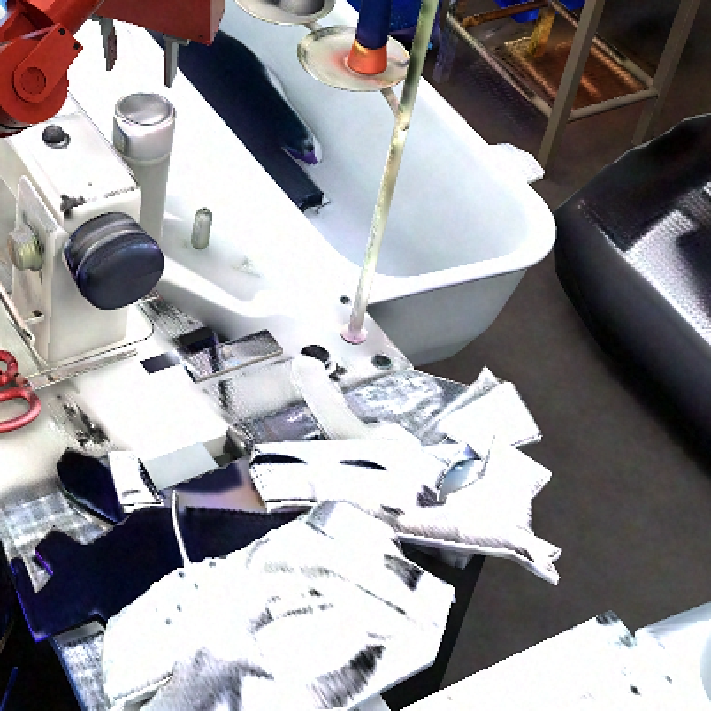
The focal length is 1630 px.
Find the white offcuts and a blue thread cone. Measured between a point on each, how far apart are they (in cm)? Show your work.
White offcuts: at (227, 614), depth ≈ 138.5 cm
Blue thread cone: at (370, 25), depth ≈ 153.2 cm
Gap across the image ≈ 53.6 cm
Depth gap = 153.2 − 138.5 = 14.7 cm
Total distance = √(gap across the image² + depth gap²) = √(53.6² + 14.7²) = 55.6 cm
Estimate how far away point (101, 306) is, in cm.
151.3
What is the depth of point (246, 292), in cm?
173.8
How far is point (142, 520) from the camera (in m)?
1.473
